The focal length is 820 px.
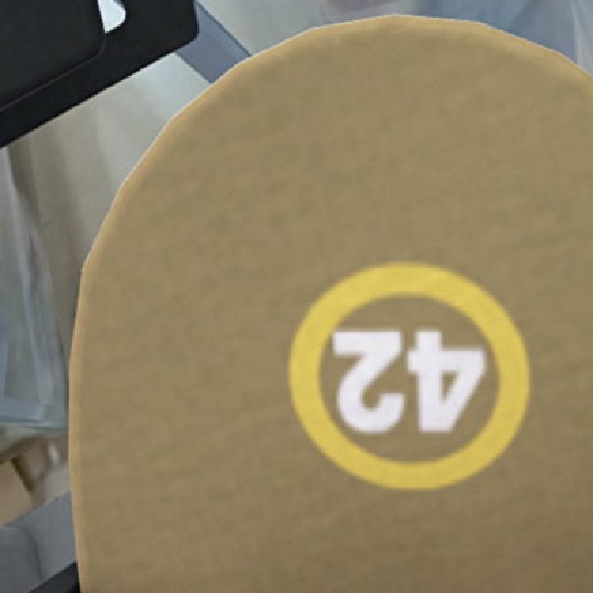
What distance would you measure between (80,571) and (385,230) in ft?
0.180

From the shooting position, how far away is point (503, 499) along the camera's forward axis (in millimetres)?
85

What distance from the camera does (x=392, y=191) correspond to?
0.079 meters

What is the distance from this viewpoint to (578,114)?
0.073m

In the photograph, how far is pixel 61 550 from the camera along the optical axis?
3.152 feet

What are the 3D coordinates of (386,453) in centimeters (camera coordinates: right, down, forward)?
(1.0, 1.7, 8.7)

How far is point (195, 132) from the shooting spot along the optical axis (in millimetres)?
82

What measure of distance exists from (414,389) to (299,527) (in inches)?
0.84

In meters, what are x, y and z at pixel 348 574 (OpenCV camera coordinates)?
(0.006, 0.031, 0.092)

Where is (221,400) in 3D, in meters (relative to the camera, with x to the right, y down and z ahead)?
(-0.008, 0.011, 0.089)

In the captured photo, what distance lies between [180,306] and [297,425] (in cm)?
1.7

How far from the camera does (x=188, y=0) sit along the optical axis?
7.27 inches

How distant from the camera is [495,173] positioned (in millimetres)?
76

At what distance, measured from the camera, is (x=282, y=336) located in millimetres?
86

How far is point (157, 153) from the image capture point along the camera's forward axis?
83mm
